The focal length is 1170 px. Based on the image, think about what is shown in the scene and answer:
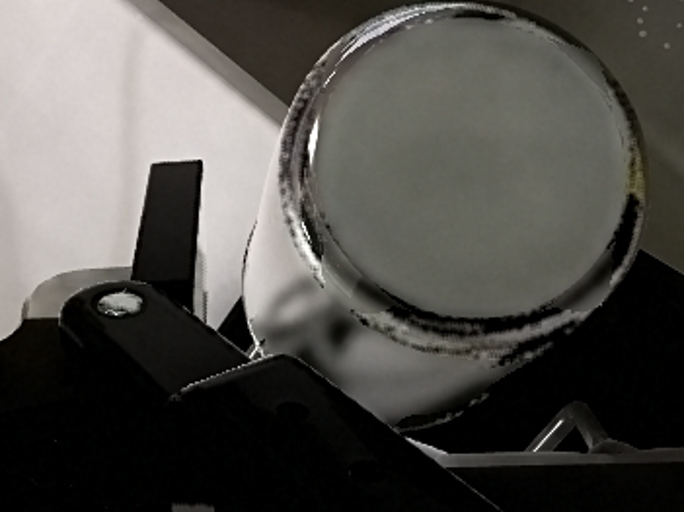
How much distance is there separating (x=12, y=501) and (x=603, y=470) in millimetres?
55

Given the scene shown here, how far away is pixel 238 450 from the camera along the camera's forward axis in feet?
0.294

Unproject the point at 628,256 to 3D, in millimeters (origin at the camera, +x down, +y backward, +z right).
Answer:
(0, -172, 41)

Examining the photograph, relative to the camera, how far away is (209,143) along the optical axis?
0.316 metres

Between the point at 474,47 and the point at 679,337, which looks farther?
the point at 679,337

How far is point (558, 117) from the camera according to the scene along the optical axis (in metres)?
0.174

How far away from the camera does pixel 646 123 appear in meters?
0.511

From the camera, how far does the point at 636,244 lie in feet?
0.567

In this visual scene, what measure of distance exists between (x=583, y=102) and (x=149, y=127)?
6.70 inches

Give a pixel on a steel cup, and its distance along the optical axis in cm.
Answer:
(503, 242), 17.0 cm

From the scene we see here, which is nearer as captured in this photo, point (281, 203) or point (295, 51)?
point (281, 203)

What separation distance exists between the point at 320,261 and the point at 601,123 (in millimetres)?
46

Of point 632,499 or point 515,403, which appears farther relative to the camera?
point 515,403

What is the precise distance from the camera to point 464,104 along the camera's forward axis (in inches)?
6.84

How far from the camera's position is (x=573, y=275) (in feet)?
0.555

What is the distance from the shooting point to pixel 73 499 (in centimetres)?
11.6

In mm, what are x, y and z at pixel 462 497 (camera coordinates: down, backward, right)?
(17, -85, 9)

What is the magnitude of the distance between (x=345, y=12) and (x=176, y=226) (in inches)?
11.43
